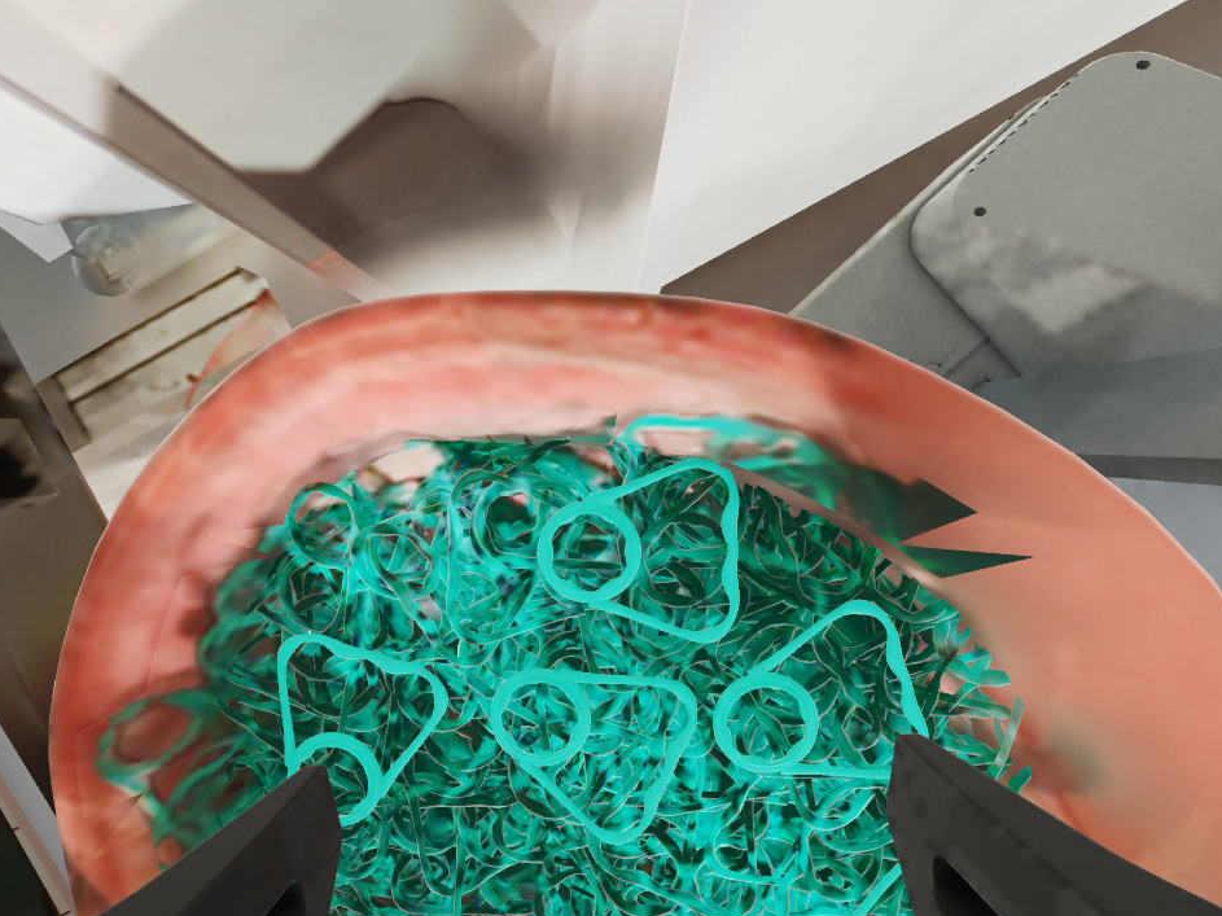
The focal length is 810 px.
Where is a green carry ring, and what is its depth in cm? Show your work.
Pixel: (630, 531)
Endpoints: (564, 506), (737, 563)
Size in the image = sqrt((737 - 564)^2 + (563 - 506)^2) = 182 px
Physical size ≈ 5.7 cm
Depth = focal length * physical size / size in the image = 810 * 5.7 / 182 = 25.4 cm
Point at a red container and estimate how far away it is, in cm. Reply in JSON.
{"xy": [1185, 790], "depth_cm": 21.8}
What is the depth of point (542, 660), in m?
0.278
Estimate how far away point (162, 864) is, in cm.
31.8
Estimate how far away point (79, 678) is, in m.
0.256
